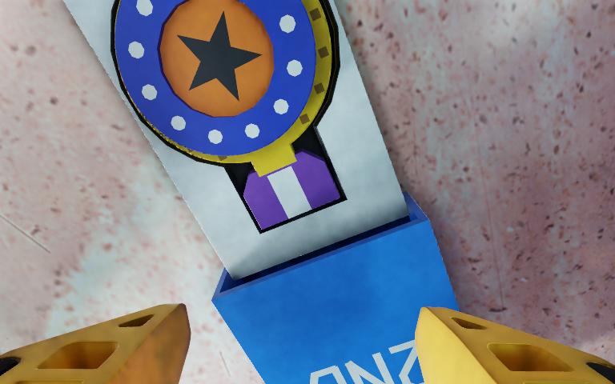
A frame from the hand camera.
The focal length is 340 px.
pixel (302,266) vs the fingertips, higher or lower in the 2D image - Higher.
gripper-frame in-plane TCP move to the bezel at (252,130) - Left by 16 millimeters, then up by 43 millimeters.
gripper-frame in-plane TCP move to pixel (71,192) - Left by 98 millimeters, then up by 11 millimeters.
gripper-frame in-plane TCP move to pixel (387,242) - Right by 31 millimeters, then up by 5 millimeters.
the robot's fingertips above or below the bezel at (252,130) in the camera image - Below.
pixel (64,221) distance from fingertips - 120 millimeters.
